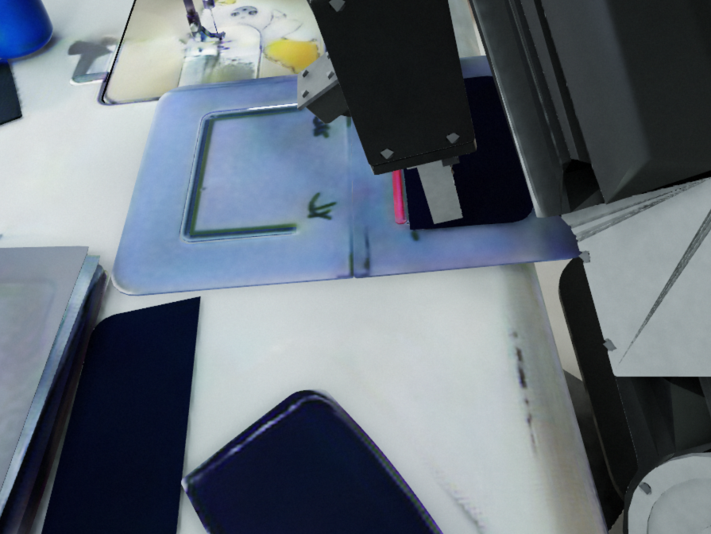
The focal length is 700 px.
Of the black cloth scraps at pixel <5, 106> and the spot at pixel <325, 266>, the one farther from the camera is the black cloth scraps at pixel <5, 106>.
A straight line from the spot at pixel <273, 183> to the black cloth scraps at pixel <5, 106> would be 249 millimetres long.
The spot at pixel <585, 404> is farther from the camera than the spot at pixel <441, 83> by 742 millimetres.
